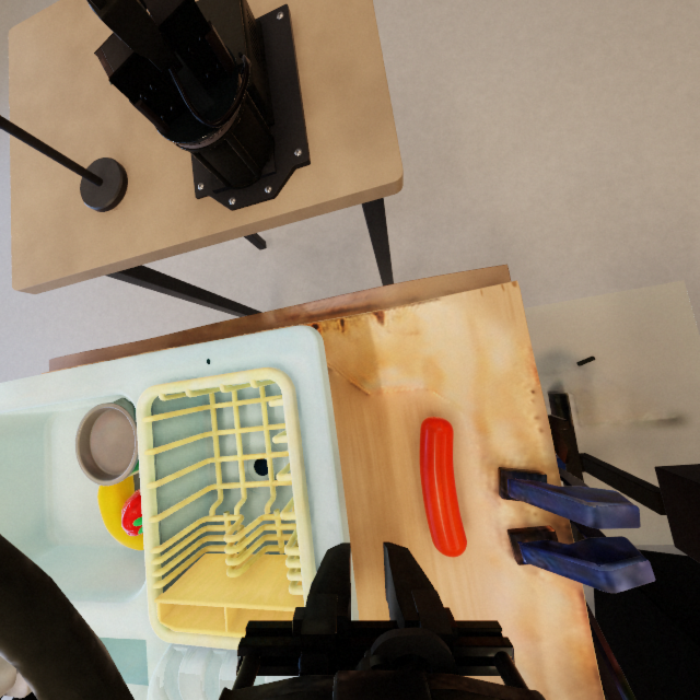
pixel (248, 471) vs the red sausage shaped toy at pixel (442, 506) farther: pixel (248, 471)
camera range to pixel (73, 55) (inches): 15.7
the red sausage shaped toy at pixel (442, 506) ↔ the yellow dish rack at pixel (243, 582) distance (inches): 6.3
viewer distance to the yellow dish rack at pixel (243, 582) (inches): 7.3
far object pixel (370, 644) vs pixel (311, 510): pixel (311, 510)
far object pixel (419, 605) vs pixel (220, 66): pixel (220, 66)
